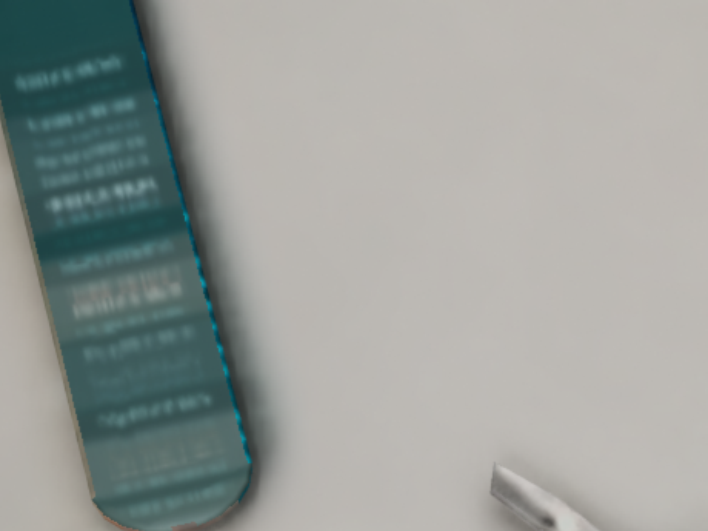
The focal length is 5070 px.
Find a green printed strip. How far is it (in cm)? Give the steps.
Pixel: (165, 333)
Edge pixels: (4, 139), (160, 102)
Size in pixels = sqrt((160 - 4)^2 + (139 - 102)^2) = 160 px
Physical size: about 1.6 cm
Depth = focal length * physical size / size in pixels = 5070 * 1.6 / 160 = 50.7 cm
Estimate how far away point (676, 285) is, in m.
0.505
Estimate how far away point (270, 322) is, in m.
0.501
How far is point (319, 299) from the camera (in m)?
0.502
